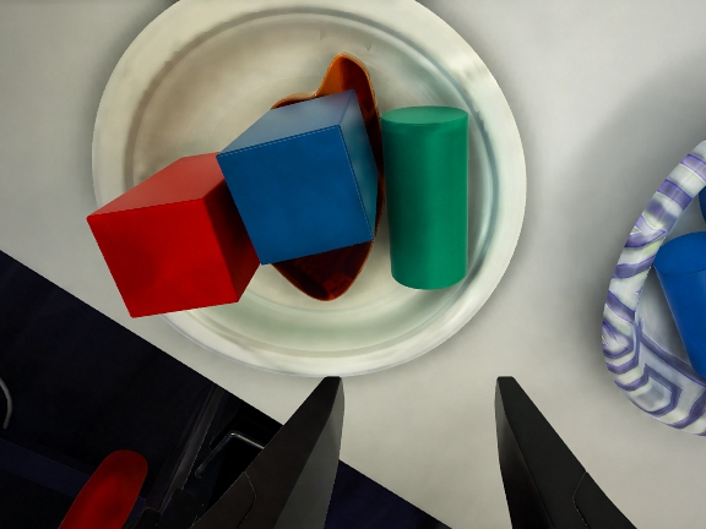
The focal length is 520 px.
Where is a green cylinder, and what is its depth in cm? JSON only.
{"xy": [419, 250], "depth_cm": 18.0}
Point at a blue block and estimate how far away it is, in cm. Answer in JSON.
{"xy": [315, 145], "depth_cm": 12.0}
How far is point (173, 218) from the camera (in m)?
0.12
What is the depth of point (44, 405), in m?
1.10
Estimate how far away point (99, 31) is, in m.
0.17
